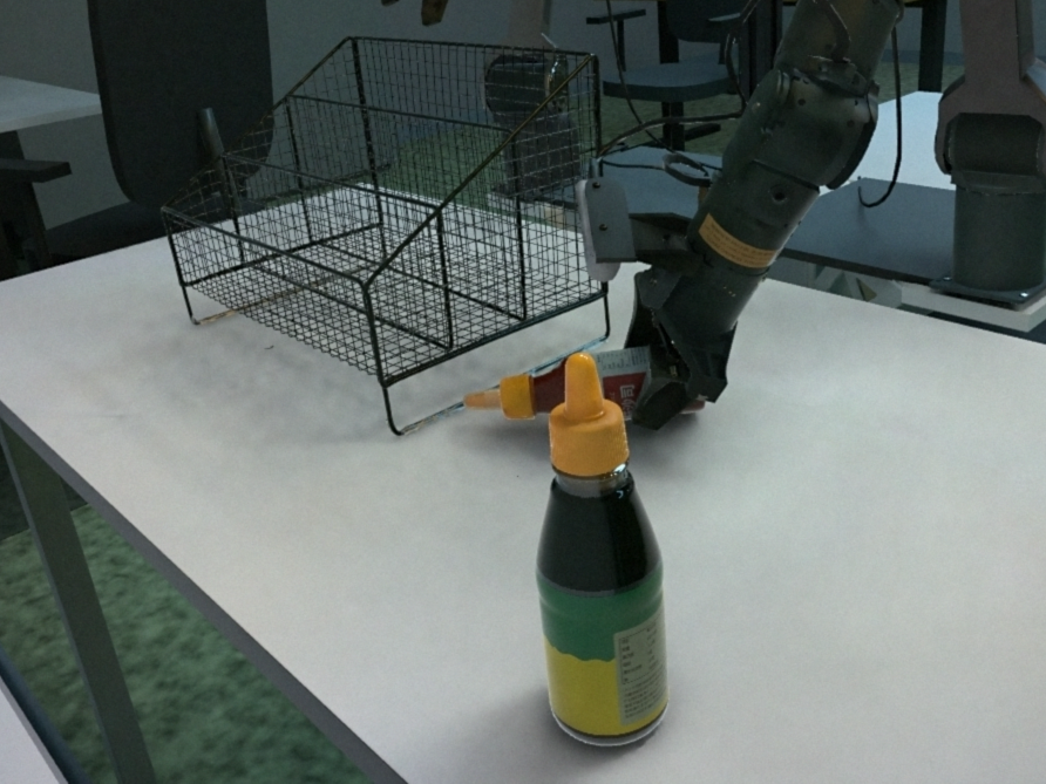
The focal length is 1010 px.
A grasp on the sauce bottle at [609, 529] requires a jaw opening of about 5.4 centimetres.
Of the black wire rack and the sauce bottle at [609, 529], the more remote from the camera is the black wire rack.
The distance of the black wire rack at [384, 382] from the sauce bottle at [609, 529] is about 33.9 centimetres.
